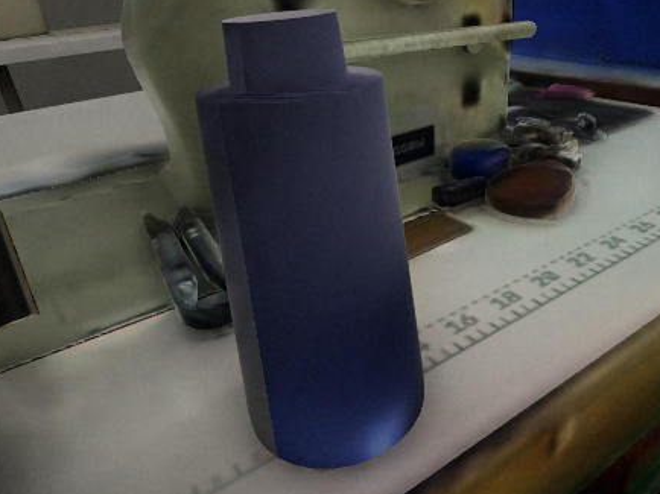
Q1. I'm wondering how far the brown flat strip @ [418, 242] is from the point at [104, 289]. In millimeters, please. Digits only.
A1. 127

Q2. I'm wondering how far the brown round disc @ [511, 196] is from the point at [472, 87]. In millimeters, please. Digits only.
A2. 86

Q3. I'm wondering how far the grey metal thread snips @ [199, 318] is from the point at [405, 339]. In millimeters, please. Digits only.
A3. 82

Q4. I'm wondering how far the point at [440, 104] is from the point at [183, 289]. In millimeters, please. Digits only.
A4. 166

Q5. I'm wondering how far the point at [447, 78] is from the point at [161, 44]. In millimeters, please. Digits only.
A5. 142

